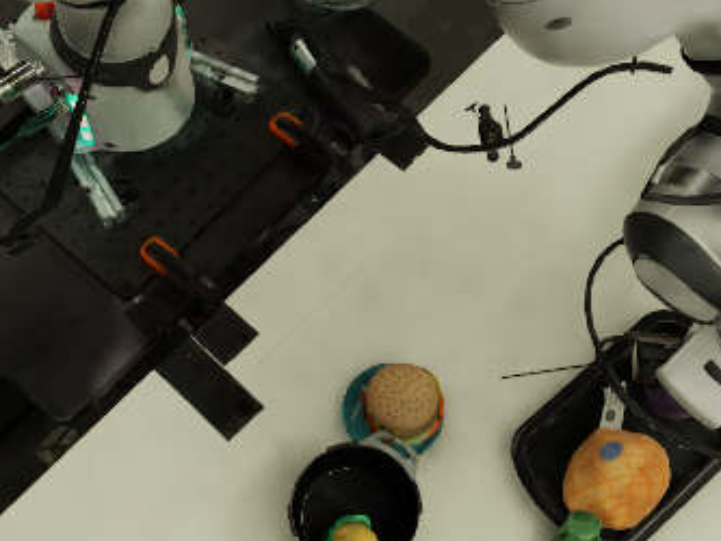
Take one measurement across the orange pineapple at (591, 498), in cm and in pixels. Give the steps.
Actual span ≈ 7.3 cm
Edge pixels: (562, 485), (639, 521)
Apparent span = √((639 − 562)² + (521 − 485)²) = 85 px
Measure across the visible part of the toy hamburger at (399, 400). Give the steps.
Actual span ≈ 8.3 cm
Edge pixels: (361, 387), (443, 416)
Apparent span = √((443 − 361)² + (416 − 387)²) = 87 px
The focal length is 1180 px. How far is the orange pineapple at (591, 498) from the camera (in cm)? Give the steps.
Distance = focal length × actual span ÷ apparent span = 1180 × 7.3 ÷ 85 = 101.3 cm
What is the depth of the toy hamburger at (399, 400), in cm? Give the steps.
Distance = focal length × actual span ÷ apparent span = 1180 × 8.3 ÷ 87 = 112.6 cm
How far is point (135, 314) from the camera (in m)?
1.24
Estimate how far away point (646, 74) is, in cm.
130.1
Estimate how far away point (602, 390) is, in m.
1.16
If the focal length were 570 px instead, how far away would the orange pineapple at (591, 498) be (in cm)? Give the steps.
Distance = focal length × actual span ÷ apparent span = 570 × 7.3 ÷ 85 = 49.0 cm
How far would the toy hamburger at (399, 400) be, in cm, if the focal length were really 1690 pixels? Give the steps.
Distance = focal length × actual span ÷ apparent span = 1690 × 8.3 ÷ 87 = 161.2 cm
